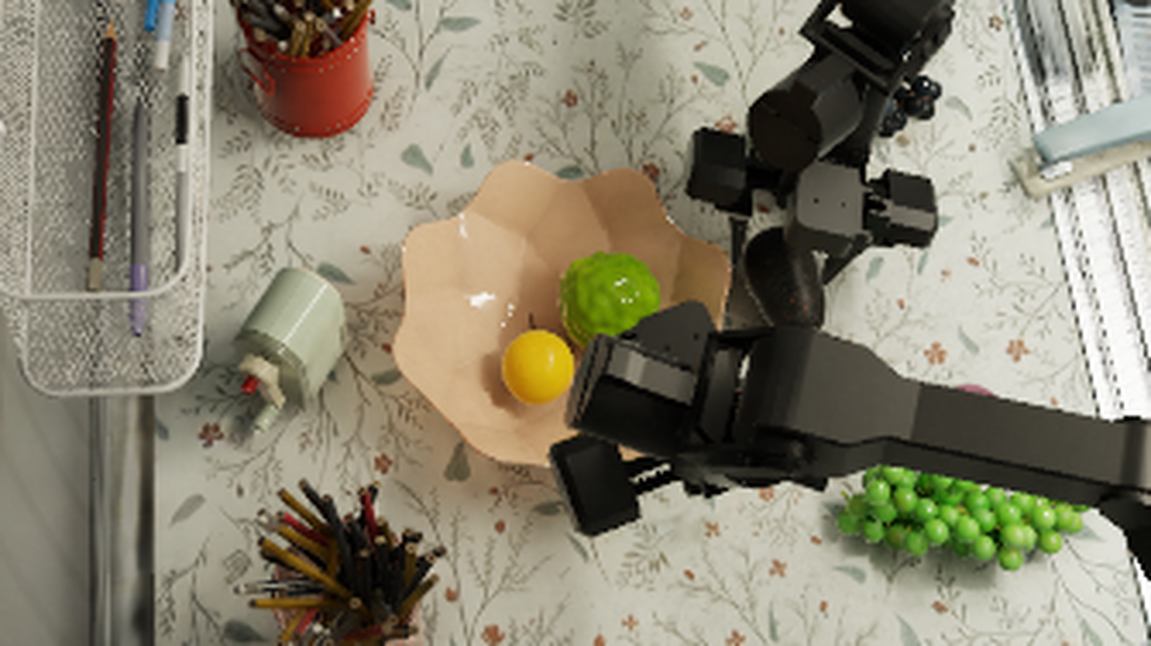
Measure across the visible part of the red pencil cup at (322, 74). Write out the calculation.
Actual size: about 9.0 cm
Endpoints: (251, 76), (370, 73)
Apparent size = sqrt((370 - 251)^2 + (76 - 73)^2) = 119 px
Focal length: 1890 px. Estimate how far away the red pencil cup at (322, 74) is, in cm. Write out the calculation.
Distance from the camera = focal length * actual size / apparent size = 1890 * 9.0 / 119 = 142.9 cm
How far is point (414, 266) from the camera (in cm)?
137.9
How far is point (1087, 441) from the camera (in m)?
0.99
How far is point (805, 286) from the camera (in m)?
1.41
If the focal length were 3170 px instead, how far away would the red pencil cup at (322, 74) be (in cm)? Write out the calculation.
Distance from the camera = focal length * actual size / apparent size = 3170 * 9.0 / 119 = 239.7 cm
